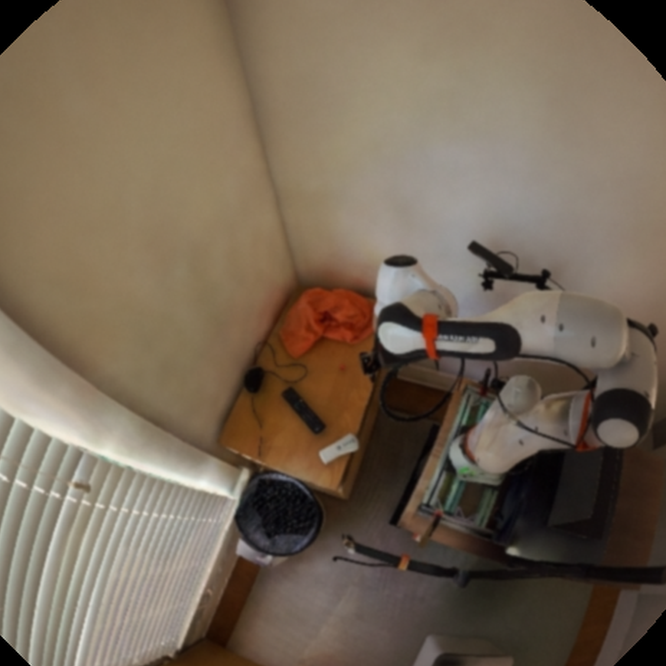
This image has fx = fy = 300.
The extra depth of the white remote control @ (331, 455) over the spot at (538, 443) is 0.448 metres.
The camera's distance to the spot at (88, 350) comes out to 0.483 metres.
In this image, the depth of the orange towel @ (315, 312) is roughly 1.143 metres.
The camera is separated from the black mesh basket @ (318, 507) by 1.095 metres.
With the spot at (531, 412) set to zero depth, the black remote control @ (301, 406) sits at 0.537 metres.
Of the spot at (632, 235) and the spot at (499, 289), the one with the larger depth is the spot at (499, 289).
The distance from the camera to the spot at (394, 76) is 0.593 metres.
